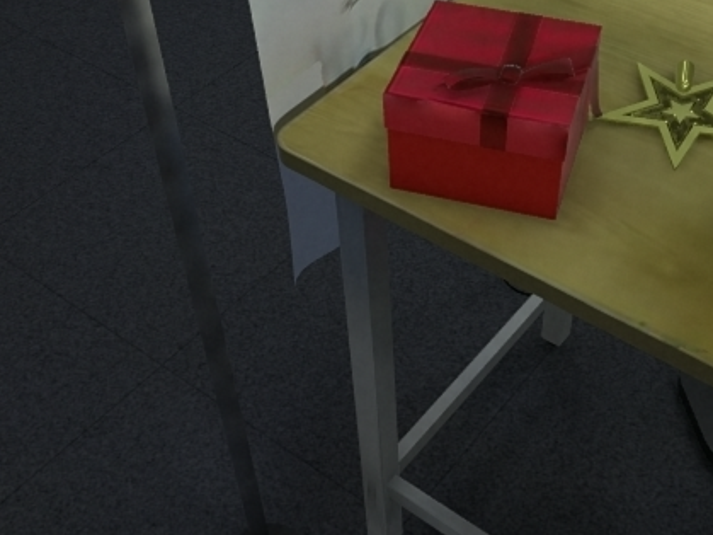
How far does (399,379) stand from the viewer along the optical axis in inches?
66.78

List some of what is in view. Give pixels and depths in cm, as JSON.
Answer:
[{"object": "gold star ornament", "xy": [644, 118], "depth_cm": 94.8}, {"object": "red gift box lid", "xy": [506, 63], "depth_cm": 85.6}]

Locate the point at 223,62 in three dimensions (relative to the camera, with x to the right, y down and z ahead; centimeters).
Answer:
(-29.9, -46.2, 234.9)

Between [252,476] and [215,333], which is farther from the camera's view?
[252,476]

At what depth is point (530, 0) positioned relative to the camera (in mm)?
1110

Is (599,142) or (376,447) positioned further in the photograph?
(376,447)

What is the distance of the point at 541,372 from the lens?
1.687 metres

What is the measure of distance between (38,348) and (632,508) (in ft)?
3.283

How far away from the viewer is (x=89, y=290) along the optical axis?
1.877 m

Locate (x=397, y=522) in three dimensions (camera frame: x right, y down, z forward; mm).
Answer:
(57, 353, 1455)

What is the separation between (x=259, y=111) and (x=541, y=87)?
1.441 m

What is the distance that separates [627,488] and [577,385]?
0.196 m

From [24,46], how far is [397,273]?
1139 millimetres

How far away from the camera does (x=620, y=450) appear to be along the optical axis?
1574mm

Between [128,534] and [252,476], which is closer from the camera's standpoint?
[252,476]

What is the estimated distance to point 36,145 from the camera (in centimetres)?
217.4

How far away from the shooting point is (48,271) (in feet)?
6.285

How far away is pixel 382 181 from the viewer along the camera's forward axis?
3.009 ft
